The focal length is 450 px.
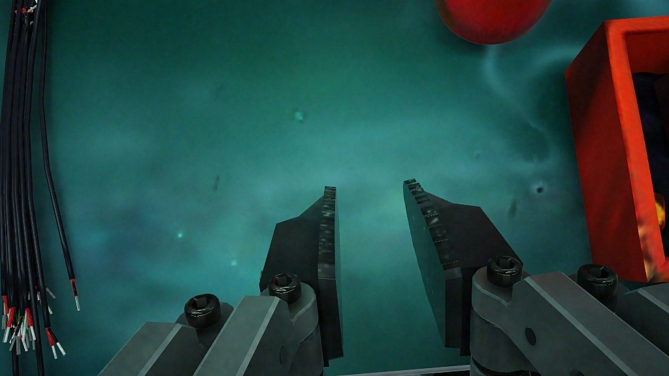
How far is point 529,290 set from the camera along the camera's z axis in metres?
0.061

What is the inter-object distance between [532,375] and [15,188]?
0.528 metres

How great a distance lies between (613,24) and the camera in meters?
0.230

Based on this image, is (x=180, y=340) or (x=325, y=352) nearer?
(x=180, y=340)

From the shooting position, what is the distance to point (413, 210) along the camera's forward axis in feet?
0.375

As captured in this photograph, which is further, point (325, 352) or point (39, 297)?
point (39, 297)

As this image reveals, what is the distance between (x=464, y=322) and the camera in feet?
0.279

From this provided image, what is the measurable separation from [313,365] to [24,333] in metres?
0.250

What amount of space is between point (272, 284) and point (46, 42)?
12.29 inches

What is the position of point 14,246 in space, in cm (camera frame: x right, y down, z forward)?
(-19.1, 3.5, 26.8)

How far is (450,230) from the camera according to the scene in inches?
3.73

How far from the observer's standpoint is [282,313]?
0.064 m

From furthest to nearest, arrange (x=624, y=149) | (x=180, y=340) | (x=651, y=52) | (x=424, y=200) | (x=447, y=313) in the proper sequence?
(x=651, y=52)
(x=624, y=149)
(x=424, y=200)
(x=447, y=313)
(x=180, y=340)

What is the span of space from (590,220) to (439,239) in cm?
21.0

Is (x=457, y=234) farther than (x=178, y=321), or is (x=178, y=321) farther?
(x=457, y=234)

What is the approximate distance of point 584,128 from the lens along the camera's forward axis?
0.258 metres

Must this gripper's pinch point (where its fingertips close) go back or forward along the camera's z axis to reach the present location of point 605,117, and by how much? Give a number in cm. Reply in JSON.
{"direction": "forward", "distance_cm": 9.2}

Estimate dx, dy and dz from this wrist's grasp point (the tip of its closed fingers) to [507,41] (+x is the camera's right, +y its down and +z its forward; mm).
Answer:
(97, -95, 140)

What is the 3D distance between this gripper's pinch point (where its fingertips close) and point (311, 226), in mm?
42

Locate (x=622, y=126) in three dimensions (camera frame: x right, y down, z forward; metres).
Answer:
(0.140, -0.030, 0.218)

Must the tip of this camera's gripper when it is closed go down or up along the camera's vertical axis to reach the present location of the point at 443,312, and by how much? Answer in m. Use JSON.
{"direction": "down", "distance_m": 0.020}

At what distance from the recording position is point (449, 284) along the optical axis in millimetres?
82

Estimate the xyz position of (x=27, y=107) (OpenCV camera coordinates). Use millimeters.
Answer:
(-195, -51, 285)

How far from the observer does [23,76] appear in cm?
28.9

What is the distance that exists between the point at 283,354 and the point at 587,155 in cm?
25.0

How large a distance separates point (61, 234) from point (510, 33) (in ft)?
0.978

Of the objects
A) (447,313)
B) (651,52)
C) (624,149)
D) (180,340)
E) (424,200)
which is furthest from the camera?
(651,52)
